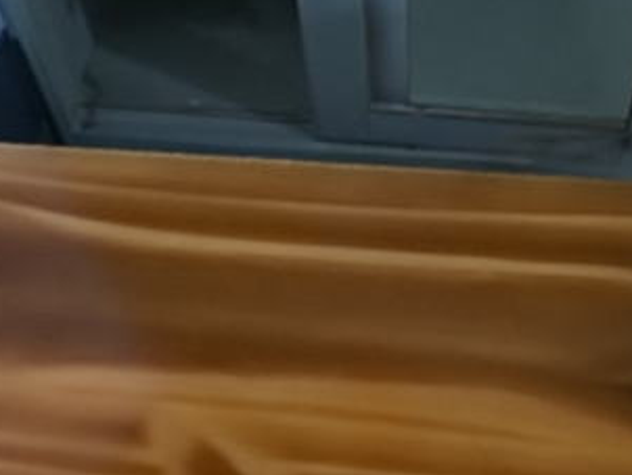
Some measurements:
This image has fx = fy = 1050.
Operator: So how far away from us is pixel <551, 266> in this picture? Answer in a sentence.
Robot: The distance between the lens and pixel <551, 266> is 0.342 m.
Operator: What margin of depth does pixel <97, 218> have over pixel <582, 450>? Answer in a sentence.
Robot: Taking pixel <582, 450> as the reference, pixel <97, 218> is farther away by 0.065 m.
Operator: Judge whether pixel <183, 459> lies more than 0.19 m away from the camera.
Robot: yes
Operator: What's the camera depth reading for pixel <563, 463>? Answer in a sentence.
Robot: Pixel <563, 463> sits 0.301 m from the camera.
Operator: Along the viewing direction, how far away is pixel <258, 427>? Answer in a sentence.
Robot: The distance from the camera to pixel <258, 427> comes out to 0.315 m.
